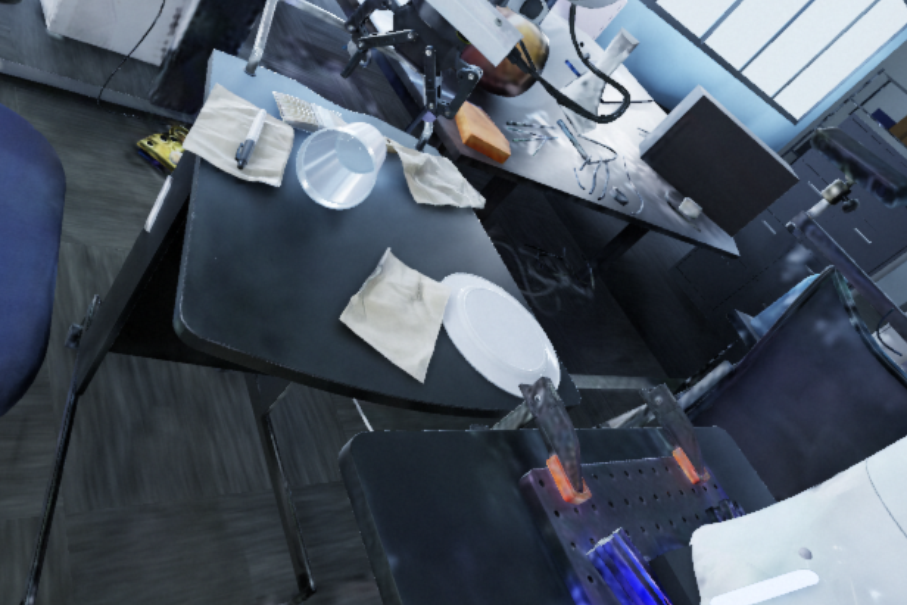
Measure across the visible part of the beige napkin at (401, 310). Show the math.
Actual size ≈ 9.9 cm
Edges: (363, 285), (437, 334)
Apparent size = √((437 - 363)² + (334 - 285)²) = 89 px
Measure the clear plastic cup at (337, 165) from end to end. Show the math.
Actual size ≈ 9.6 cm
Edges: (295, 165), (380, 165)
Apparent size = 380 - 295 = 85 px
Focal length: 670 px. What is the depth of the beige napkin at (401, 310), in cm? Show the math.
Distance = focal length × actual size / apparent size = 670 × 9.9 / 89 = 74.5 cm
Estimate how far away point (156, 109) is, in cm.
189.1
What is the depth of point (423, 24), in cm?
69.3
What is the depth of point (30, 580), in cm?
88.3
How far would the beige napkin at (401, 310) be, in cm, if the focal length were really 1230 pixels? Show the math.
Distance = focal length × actual size / apparent size = 1230 × 9.9 / 89 = 136.8 cm
